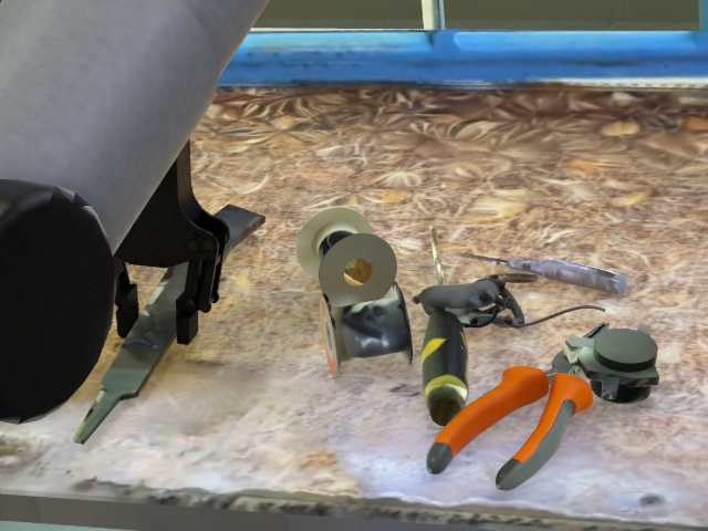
Does the camera see the dark grey round disc @ (621, 374) from a shorter distance than the spot at pixel (131, 93)? Reply YES or NO. NO.
Estimate the real-world distance between the dark grey round disc @ (621, 374) and the spot at pixel (132, 381). About 0.29 m.
At what distance from the camera does the spot at pixel (25, 362) appear? About 0.76 m.
In this picture, how far from the camera is the spot at pixel (360, 294)? About 1.40 m.
From this vantage point, how far off is the grey flat file @ (151, 325)? About 1.38 m.
what is distance between the spot at pixel (25, 362) and the grey flat file @ (151, 325) About 0.63 m.
